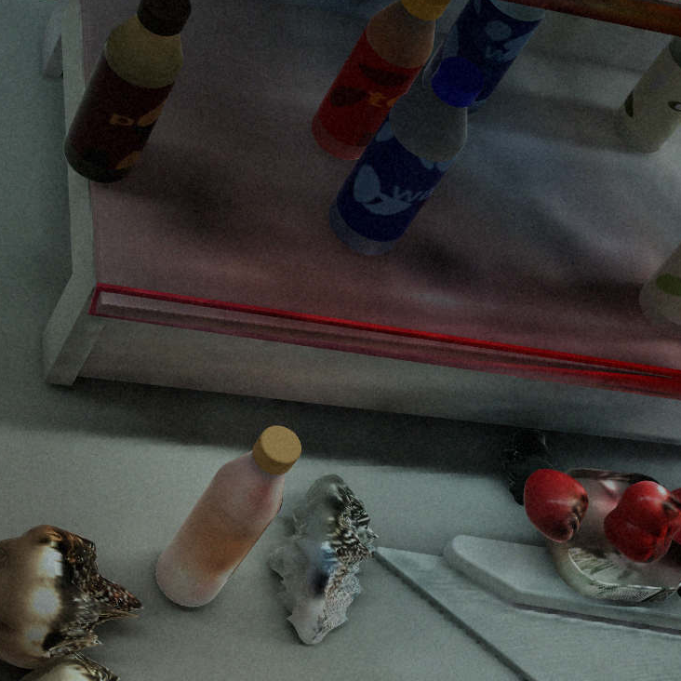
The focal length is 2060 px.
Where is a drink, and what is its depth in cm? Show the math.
Location: (400, 161)
Opposite edges: (375, 132), (442, 176)
Size in pixels = √((442 - 375)² + (176 - 132)²) = 80 px
Physical size ≈ 6.8 cm
Depth = focal length · physical size / size in pixels = 2060 · 6.8 / 80 = 175.1 cm
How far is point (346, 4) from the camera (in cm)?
197.9
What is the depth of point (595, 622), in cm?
185.9
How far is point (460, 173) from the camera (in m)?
1.92
